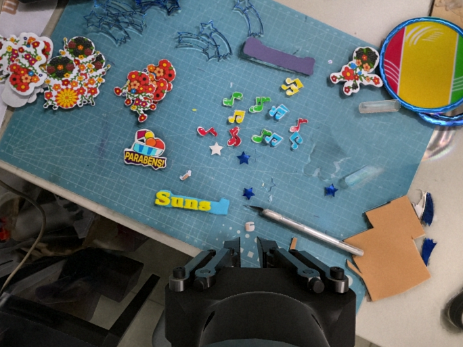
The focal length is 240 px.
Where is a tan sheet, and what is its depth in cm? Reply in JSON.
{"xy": [382, 249], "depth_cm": 27.0}
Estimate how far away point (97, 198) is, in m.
0.273
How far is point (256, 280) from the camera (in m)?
0.126
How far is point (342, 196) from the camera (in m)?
0.276
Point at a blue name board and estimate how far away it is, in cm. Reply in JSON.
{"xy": [214, 207], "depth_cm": 27.1}
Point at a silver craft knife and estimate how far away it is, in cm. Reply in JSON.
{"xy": [324, 236], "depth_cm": 26.5}
